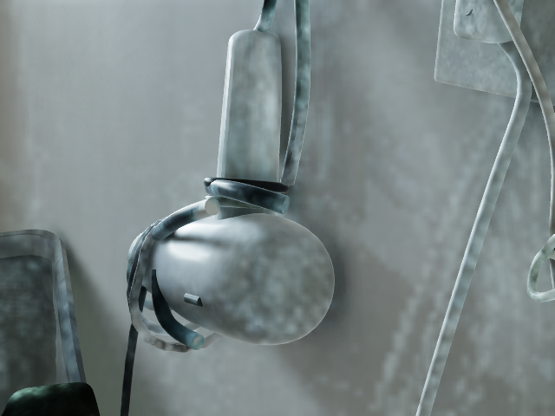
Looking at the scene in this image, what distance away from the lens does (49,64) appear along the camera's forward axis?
82.6cm

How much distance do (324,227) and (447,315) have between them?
0.146m

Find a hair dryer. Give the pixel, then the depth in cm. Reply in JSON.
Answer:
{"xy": [223, 238], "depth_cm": 41.6}

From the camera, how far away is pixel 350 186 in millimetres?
409

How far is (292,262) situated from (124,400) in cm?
21.7

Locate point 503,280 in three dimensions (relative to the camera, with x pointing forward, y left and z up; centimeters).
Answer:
(32.8, -10.1, -3.2)

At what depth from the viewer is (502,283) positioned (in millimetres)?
329

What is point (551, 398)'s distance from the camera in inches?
12.44

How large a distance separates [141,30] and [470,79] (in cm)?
36.2

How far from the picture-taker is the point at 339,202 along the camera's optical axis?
420mm

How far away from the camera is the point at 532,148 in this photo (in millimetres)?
305

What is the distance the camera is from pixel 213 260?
1.349ft

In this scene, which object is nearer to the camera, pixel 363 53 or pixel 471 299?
pixel 471 299

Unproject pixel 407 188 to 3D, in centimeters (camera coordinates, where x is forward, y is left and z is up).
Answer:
(37.1, -6.6, 1.0)

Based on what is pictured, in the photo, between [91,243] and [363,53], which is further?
[91,243]

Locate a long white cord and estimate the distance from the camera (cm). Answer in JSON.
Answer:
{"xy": [492, 183], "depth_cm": 29.0}

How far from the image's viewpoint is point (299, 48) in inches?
15.21

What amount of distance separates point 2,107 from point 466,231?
0.854 m

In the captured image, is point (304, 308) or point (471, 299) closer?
point (471, 299)
